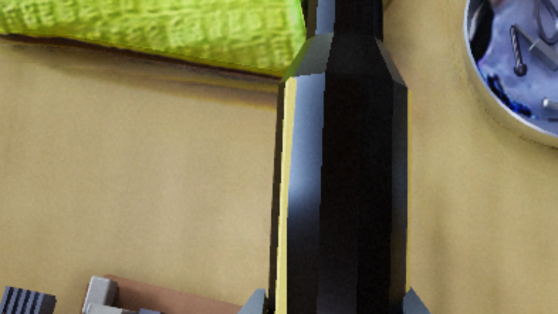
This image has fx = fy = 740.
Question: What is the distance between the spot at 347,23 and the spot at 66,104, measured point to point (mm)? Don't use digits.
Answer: two hundred one millimetres

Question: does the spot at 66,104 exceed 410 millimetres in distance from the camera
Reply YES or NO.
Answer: NO

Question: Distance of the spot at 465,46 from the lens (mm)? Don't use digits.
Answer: two hundred seventy-three millimetres

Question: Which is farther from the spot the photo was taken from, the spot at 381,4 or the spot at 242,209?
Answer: the spot at 242,209

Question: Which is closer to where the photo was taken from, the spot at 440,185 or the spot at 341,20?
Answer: the spot at 341,20

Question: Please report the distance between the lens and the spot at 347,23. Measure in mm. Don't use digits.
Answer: one hundred sixteen millimetres

